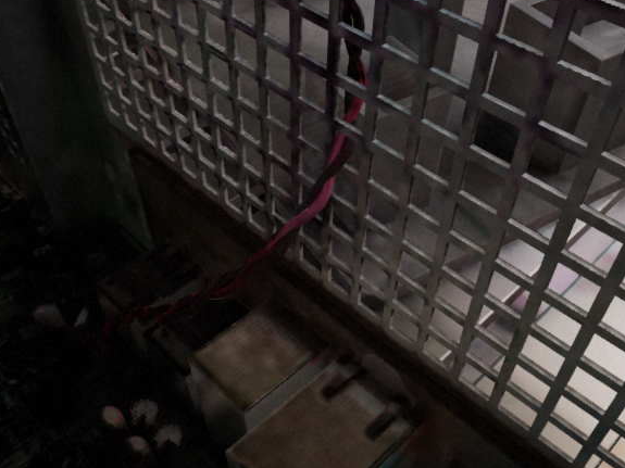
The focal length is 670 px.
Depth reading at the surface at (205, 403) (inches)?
4.5 in

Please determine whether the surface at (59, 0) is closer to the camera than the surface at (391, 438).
nope

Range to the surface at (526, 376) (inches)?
6.4 in

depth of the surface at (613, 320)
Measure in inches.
6.8 in

